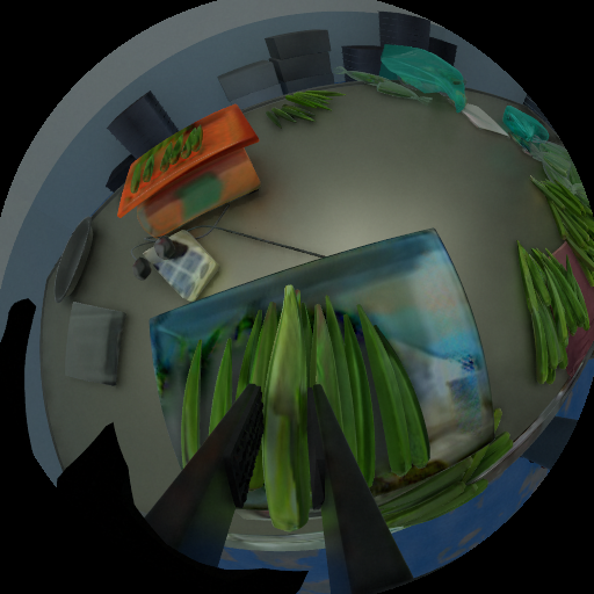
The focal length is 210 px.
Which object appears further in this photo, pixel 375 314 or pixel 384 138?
pixel 384 138

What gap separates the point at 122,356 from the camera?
34.7cm

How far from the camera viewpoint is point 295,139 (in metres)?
0.41

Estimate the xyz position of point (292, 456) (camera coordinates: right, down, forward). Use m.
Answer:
(-0.002, 0.072, 0.077)

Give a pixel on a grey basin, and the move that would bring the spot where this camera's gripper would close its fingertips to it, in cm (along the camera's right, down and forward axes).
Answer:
[78,238], offset (-99.7, -32.1, 48.0)

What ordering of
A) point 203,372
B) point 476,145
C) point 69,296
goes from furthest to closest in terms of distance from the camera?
point 69,296 > point 476,145 > point 203,372

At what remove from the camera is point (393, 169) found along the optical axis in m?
0.34

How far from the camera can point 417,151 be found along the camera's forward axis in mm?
345

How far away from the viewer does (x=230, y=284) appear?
1.097 ft

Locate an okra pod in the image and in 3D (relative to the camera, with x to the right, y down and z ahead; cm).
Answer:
(287, 401), at (-0.4, 4.6, 8.5)

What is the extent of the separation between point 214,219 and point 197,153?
142 millimetres

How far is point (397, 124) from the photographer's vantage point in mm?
380

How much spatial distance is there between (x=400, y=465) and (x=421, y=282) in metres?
0.17

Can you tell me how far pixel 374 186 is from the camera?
33.6 cm

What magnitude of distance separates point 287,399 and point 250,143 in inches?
14.25

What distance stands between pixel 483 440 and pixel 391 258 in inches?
8.31

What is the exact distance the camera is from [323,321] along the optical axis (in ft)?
0.52

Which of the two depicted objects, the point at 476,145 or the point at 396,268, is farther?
the point at 476,145

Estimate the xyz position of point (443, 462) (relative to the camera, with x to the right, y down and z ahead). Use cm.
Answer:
(13.6, 15.3, 11.9)
